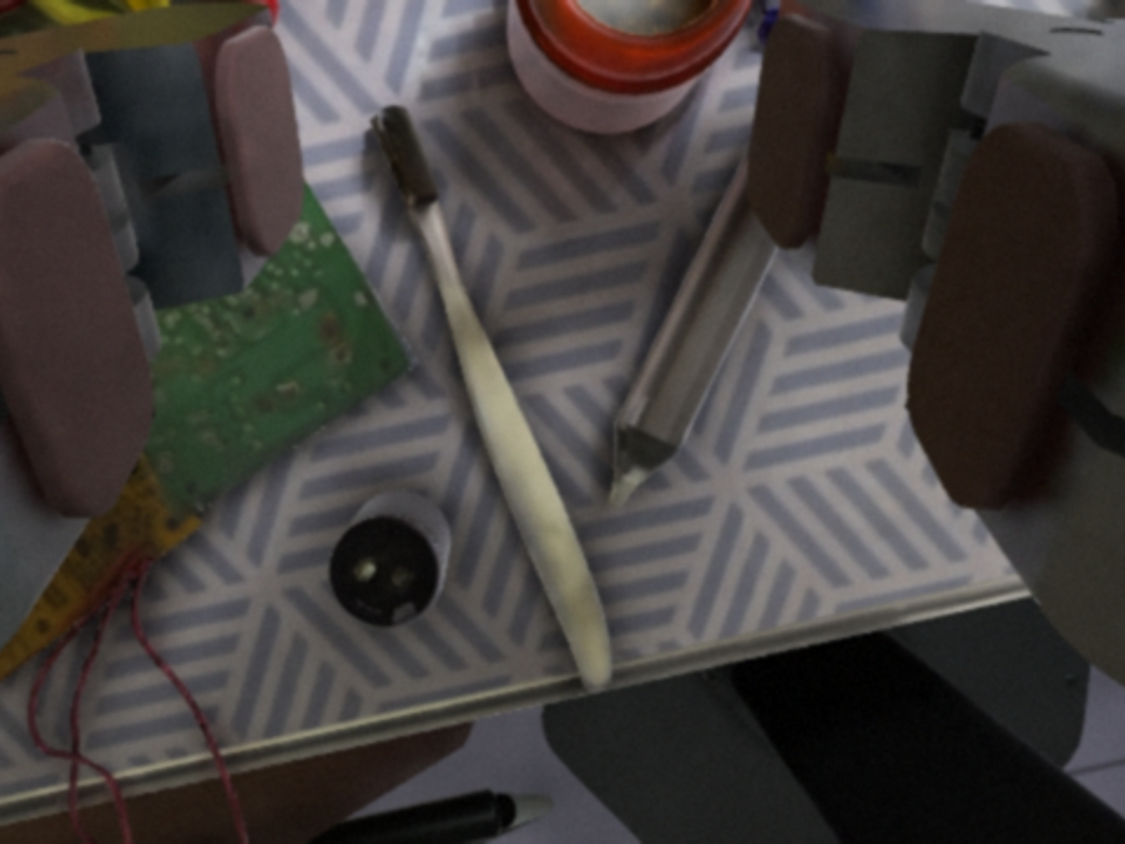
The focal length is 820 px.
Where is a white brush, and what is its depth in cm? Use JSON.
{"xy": [584, 641], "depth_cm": 27.1}
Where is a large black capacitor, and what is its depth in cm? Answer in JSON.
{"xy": [378, 561], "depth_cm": 24.0}
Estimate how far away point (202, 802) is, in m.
0.475
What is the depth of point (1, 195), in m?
0.058
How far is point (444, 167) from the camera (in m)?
0.266
